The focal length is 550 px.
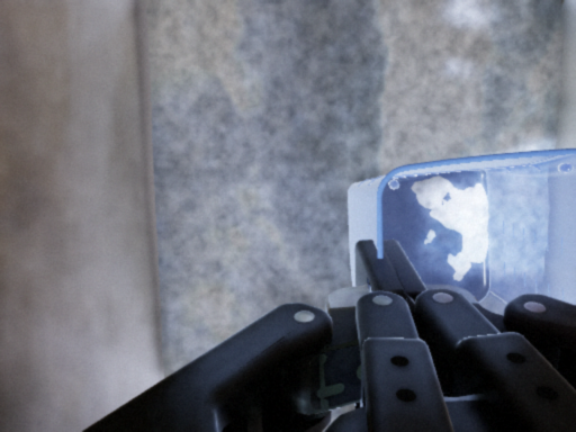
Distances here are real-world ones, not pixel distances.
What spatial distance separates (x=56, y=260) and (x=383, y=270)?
78mm

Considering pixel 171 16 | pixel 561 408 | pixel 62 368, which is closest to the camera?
pixel 561 408

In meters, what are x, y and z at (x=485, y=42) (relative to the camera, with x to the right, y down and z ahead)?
(0.075, -0.066, 0.210)

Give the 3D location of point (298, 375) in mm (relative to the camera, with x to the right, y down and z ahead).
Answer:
(2, 33, 116)

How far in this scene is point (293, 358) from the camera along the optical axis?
109mm

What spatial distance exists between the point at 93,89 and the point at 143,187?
6.3cm

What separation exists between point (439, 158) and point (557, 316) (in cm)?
10.9

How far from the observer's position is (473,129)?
0.708 ft

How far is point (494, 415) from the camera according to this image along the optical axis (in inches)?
3.56

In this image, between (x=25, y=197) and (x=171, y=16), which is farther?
(x=171, y=16)

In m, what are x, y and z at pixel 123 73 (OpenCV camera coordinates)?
(-0.054, -0.046, 0.180)

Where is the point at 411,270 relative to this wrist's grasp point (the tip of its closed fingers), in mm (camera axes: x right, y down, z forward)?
(5, -2, -27)

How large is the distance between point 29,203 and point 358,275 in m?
0.09

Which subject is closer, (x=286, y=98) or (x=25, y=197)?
(x=25, y=197)

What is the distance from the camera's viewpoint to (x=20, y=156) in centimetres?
9.7

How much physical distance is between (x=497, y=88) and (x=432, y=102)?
2.5cm

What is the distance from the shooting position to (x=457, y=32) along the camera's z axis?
0.21 m

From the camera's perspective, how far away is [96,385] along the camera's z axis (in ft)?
0.46

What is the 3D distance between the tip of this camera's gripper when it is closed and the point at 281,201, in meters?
0.06

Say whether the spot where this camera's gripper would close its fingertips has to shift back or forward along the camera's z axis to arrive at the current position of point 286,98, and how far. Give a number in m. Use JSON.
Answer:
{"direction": "forward", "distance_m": 0.037}

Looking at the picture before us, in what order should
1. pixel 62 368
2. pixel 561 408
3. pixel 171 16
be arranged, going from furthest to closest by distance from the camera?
pixel 171 16 > pixel 62 368 > pixel 561 408

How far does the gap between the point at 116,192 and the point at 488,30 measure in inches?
5.87

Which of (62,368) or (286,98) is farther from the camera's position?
(286,98)

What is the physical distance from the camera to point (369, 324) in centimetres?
11.3

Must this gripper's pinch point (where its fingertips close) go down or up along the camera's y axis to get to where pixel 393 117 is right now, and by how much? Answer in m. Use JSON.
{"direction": "up", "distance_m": 0.054}

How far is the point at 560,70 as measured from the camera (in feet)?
0.69

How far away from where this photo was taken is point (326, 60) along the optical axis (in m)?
0.20
